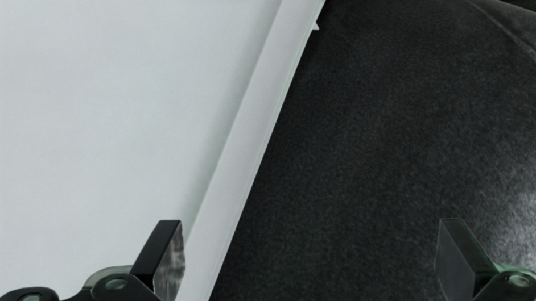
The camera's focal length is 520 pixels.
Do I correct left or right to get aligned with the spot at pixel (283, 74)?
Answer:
Left.
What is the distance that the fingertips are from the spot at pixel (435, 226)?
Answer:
14 in.
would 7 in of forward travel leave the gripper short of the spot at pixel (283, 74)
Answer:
Yes.
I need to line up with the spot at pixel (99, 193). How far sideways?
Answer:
Left by 4 in.
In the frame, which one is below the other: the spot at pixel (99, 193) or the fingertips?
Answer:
The fingertips.
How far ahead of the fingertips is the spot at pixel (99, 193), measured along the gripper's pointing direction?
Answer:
4 in.
